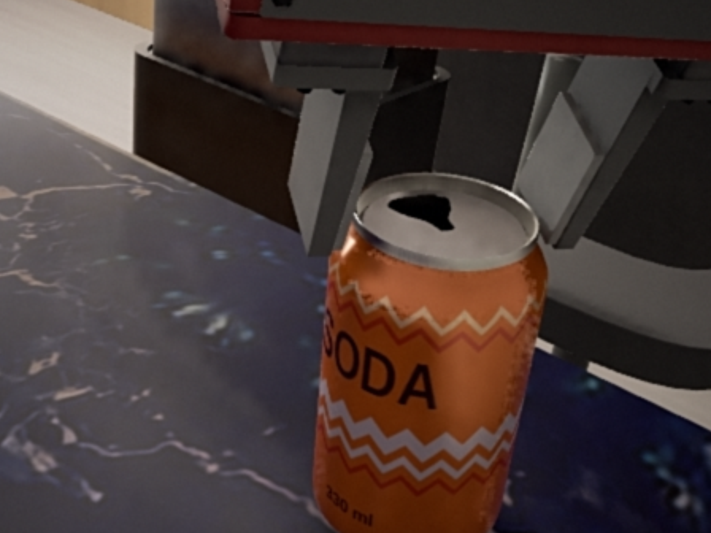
- How far off is the spot at pixel <286, 99> from whoever took this picture? Give it in millimeters.
- Approximately 601 millimeters.
- Camera distance of the orange drink can near <410, 425>? Give it in millimeters.
- Maybe 287 millimeters.
- Distance of the spot at pixel <227, 181> from the lens? Give it in millimeters.
- 641 millimeters from the camera.
- Could you estimate how far the spot at pixel <549, 308> is from the camera? Give it in millimeters.
- About 1070 millimeters.
- distance camera the spot at pixel <424, 529>
Give it in millimeters.
- Approximately 307 millimeters.
- Find the depth of the spot at pixel <646, 65>. Give it in millimeters.
- Around 245 millimeters.
- For this image, determine the depth of the spot at pixel <375, 516>. Give it in millimeters.
- Close to 308 millimeters.
